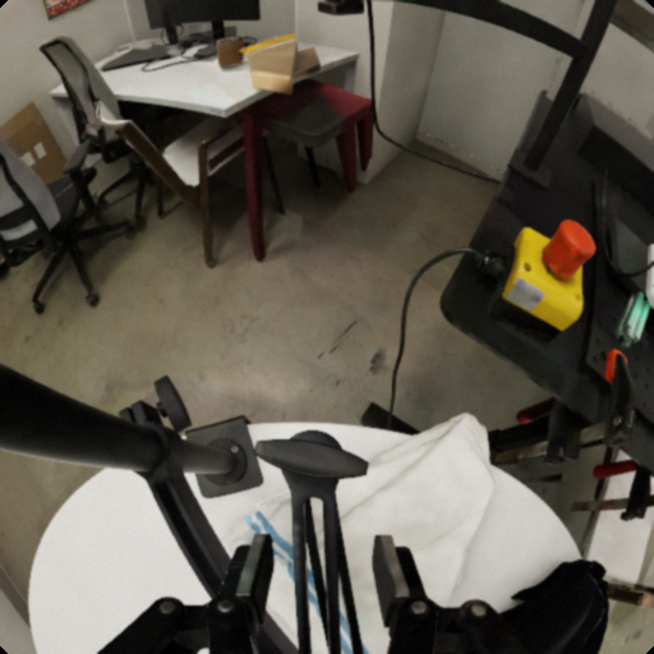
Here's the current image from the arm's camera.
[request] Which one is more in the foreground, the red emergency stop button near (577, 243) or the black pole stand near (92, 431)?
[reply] the black pole stand
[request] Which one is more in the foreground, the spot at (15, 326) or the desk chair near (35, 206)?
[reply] the desk chair near (35, 206)
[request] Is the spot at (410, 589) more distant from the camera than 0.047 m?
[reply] yes
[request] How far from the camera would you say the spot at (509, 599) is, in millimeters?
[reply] 250 mm
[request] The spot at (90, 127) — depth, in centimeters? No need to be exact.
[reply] 95 cm
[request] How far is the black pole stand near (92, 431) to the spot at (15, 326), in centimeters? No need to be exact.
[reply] 189 cm
